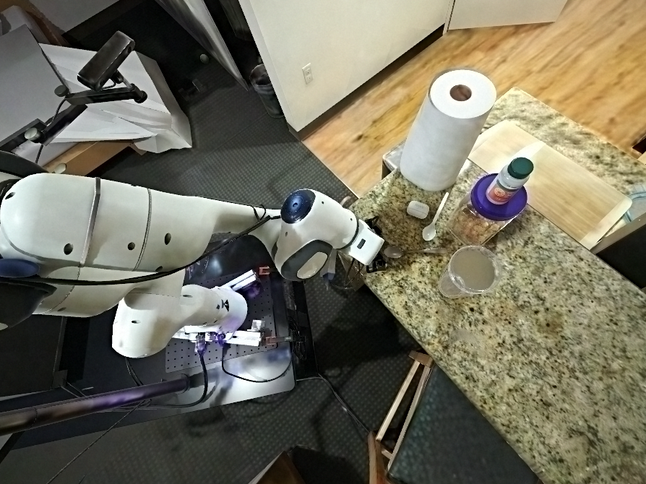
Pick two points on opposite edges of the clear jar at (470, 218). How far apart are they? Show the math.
Real span ≈ 11.0 cm
Edges: (455, 209), (495, 234)
Span in the image = √((495 − 455)² + (234 − 209)²) = 47 px
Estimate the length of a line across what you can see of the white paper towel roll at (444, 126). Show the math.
Real span ≈ 14.8 cm
Edges: (417, 114), (475, 141)
Span in the image = √((475 − 417)² + (141 − 114)²) = 64 px
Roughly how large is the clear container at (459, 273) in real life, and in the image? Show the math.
Real span ≈ 12.0 cm
Edges: (442, 271), (502, 271)
Span in the image = 502 − 442 = 60 px
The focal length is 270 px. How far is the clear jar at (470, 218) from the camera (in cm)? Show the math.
Depth = focal length × real span ÷ span in the image = 270 × 11.0 ÷ 47 = 63.2 cm
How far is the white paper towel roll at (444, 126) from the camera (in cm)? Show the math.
Depth = focal length × real span ÷ span in the image = 270 × 14.8 ÷ 64 = 62.4 cm
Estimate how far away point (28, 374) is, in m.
0.88
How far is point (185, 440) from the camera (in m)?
1.54
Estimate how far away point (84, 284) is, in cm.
29.9
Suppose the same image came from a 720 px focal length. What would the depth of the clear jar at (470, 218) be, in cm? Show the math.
Depth = focal length × real span ÷ span in the image = 720 × 11.0 ÷ 47 = 168.5 cm
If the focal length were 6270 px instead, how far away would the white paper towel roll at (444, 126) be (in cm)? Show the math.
Depth = focal length × real span ÷ span in the image = 6270 × 14.8 ÷ 64 = 1449.9 cm
